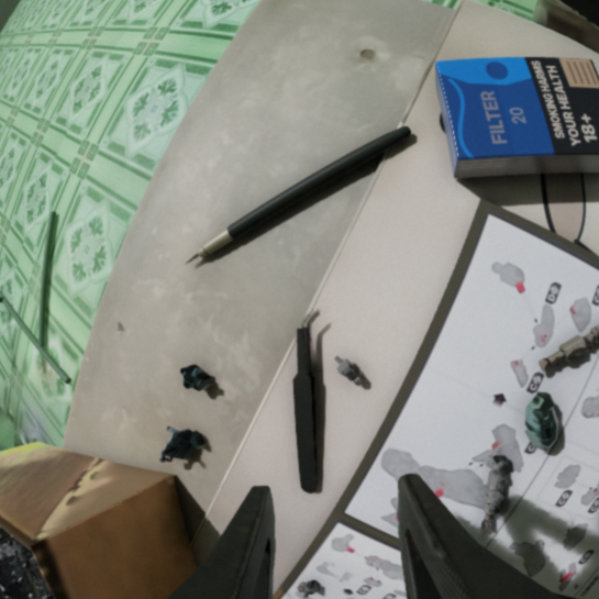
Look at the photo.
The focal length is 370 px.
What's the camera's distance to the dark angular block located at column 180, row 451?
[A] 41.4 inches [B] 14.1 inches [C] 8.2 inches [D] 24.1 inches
[C]
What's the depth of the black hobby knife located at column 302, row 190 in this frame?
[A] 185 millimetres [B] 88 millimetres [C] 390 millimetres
[A]
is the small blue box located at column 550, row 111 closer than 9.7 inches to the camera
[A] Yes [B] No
[A]
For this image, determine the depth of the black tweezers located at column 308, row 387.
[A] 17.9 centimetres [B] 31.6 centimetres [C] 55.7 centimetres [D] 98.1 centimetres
[A]
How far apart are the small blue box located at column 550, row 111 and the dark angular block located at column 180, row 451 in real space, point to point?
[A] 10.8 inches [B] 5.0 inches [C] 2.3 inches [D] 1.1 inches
[A]
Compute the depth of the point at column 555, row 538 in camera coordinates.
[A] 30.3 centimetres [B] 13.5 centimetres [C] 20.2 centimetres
[B]
